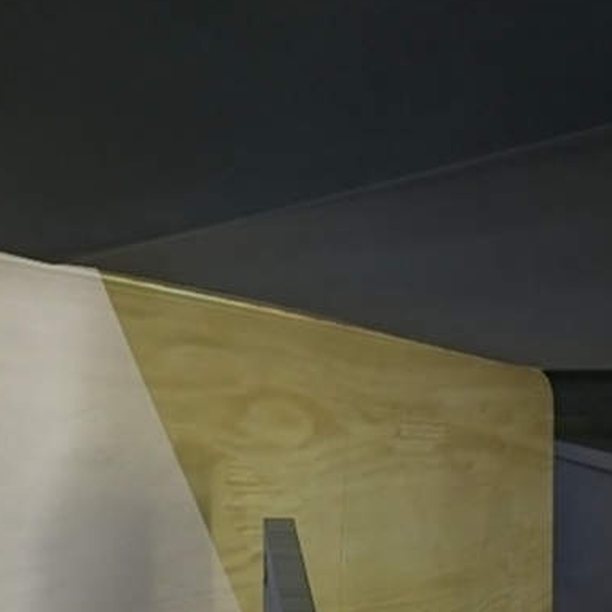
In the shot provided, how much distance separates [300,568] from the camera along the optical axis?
7.67 inches

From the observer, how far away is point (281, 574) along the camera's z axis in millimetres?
189

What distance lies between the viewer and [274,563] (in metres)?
0.198

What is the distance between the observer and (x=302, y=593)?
0.573ft

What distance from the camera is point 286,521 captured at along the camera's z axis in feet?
0.805

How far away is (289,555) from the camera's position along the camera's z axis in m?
0.206

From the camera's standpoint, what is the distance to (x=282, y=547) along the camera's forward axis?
214 mm
